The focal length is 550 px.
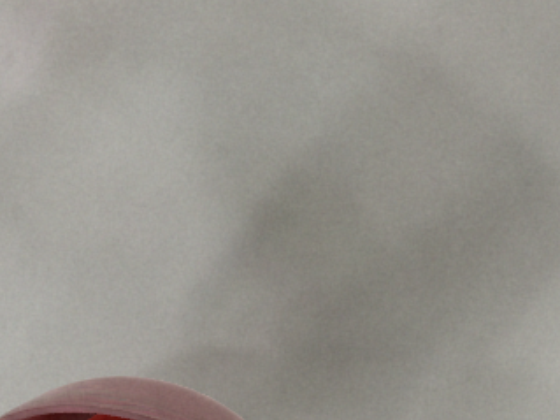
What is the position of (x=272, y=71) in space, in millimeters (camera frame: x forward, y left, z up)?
(300, 3, 76)

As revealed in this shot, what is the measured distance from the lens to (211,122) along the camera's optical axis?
0.996ft

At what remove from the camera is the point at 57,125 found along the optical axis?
302 mm

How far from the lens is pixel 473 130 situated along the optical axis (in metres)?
0.308

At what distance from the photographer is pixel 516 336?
0.331 m

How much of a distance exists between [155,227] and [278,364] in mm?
111

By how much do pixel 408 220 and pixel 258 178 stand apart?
0.294 feet

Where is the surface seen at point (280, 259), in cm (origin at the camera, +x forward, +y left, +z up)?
(31.8, 0.0, -2.8)

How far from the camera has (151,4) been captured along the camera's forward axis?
0.291m

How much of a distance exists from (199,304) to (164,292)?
2.2 centimetres

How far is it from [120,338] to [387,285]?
0.535 feet

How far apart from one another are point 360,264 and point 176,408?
16.6 centimetres

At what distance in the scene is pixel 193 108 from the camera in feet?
0.991

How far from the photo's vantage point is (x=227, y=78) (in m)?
0.300

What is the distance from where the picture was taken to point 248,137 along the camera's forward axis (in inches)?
12.04

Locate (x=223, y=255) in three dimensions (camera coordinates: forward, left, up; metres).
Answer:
(0.317, 0.032, -0.026)

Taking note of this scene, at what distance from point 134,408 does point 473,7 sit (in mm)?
272

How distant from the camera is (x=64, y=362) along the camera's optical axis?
0.327m
